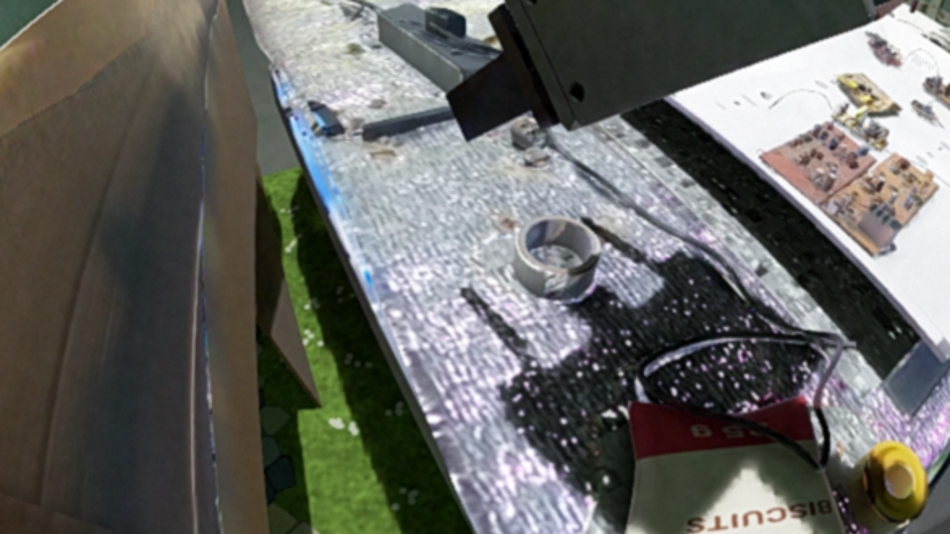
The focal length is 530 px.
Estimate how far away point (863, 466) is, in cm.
17.1
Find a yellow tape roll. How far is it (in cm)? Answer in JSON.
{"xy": [899, 465], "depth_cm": 16.5}
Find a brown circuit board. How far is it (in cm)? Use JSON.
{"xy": [884, 199], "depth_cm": 31.0}
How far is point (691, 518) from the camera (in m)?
0.167
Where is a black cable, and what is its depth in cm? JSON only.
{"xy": [832, 337], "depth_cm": 22.5}
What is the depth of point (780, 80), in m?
0.468
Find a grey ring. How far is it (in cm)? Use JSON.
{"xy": [552, 277], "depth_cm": 26.7}
